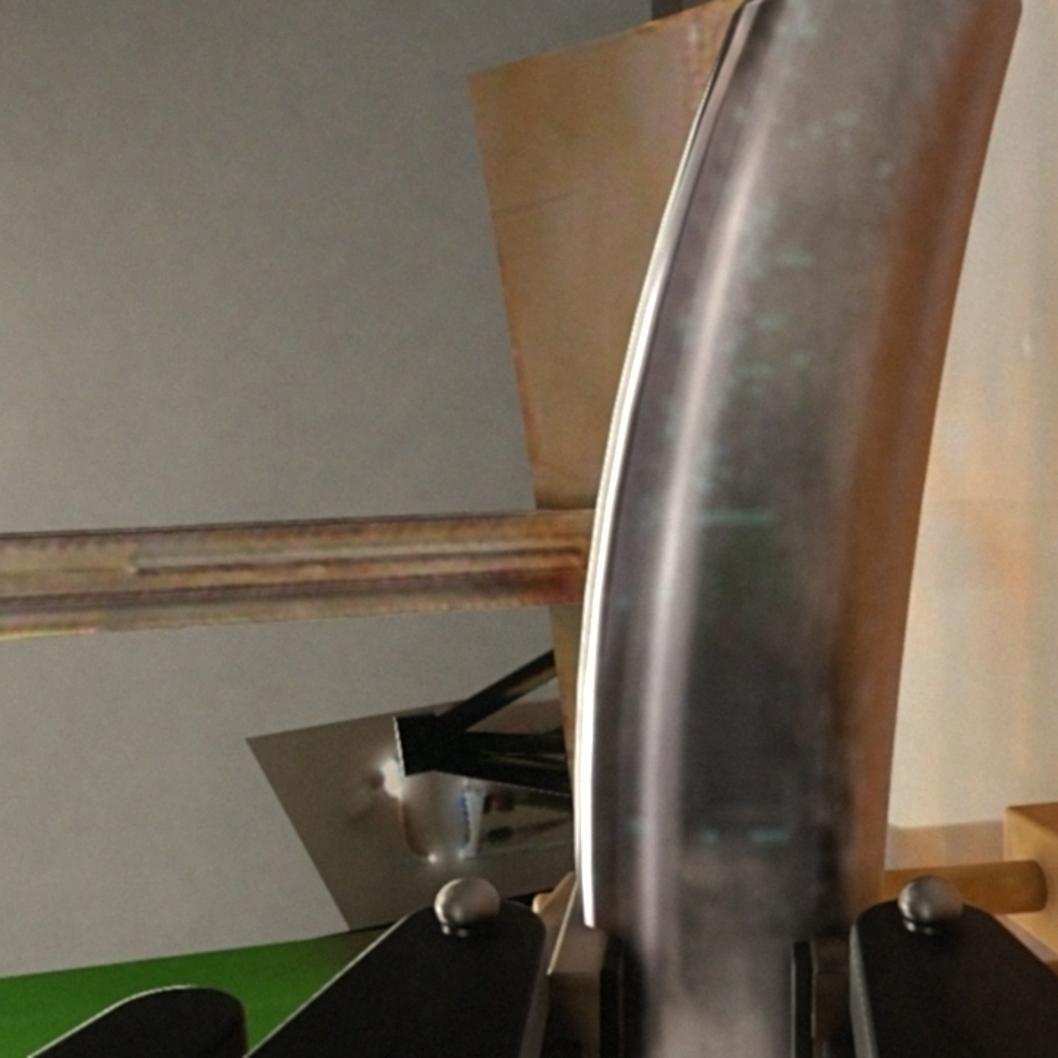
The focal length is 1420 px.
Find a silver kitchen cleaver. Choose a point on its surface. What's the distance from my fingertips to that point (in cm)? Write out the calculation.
Where the fingertips would meet: at (707, 921), depth ≈ 14.8 cm
Silver kitchen cleaver: at (776, 253), depth ≈ 11.2 cm
Forward = object depth - fingertip depth = 11.2 - 14.8 = -3.6 cm
Right of the fingertips ≈ 0.6 cm
Down from the fingertips ≈ -6.4 cm
Total distance = √(forward² + right² + down²) = √((-3.6)² + 0.6² + (-6.4)²) = 7.4 cm
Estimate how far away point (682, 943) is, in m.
0.12
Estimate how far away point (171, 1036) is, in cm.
9.5
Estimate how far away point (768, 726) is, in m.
0.12
